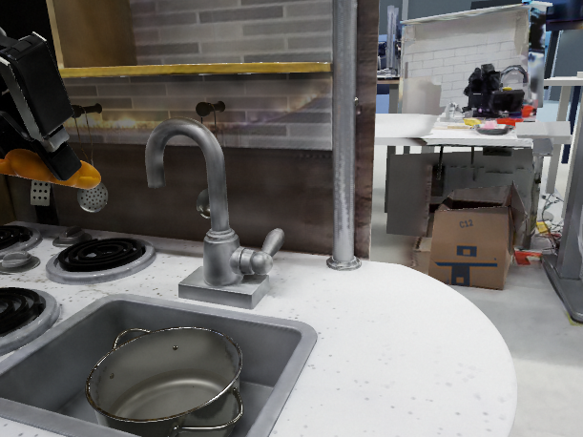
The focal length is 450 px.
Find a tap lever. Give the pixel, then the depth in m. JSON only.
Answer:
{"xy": [250, 265], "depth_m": 0.473}

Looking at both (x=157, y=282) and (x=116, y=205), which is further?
(x=116, y=205)

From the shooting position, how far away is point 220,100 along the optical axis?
0.56m

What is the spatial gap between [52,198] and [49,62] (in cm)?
52.6

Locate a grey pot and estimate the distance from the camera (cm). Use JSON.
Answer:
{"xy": [190, 404], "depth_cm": 43.1}

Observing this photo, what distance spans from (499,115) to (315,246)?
1.45m

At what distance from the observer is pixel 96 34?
0.51 meters

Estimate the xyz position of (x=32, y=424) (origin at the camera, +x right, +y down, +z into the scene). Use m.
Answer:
(-0.185, 0.147, 0.320)

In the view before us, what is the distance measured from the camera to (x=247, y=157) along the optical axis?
595 millimetres

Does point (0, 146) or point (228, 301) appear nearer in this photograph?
point (0, 146)

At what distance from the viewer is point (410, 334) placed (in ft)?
1.38

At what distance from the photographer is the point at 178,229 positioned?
2.194ft

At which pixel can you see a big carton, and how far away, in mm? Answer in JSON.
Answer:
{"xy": [482, 257], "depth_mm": 1662}

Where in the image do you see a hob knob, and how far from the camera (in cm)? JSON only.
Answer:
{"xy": [22, 257], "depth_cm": 58.5}

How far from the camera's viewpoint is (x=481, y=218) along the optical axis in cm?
161.5

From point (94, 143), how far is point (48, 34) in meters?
0.16

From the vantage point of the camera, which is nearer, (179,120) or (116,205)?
(179,120)

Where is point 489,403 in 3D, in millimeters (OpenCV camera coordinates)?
(147, 137, 331)

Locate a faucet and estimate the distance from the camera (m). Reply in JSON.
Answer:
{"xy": [158, 174], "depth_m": 0.493}

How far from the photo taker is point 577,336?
4.552 ft

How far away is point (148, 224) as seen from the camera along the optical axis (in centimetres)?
68.5

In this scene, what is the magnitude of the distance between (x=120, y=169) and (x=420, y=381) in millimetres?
519
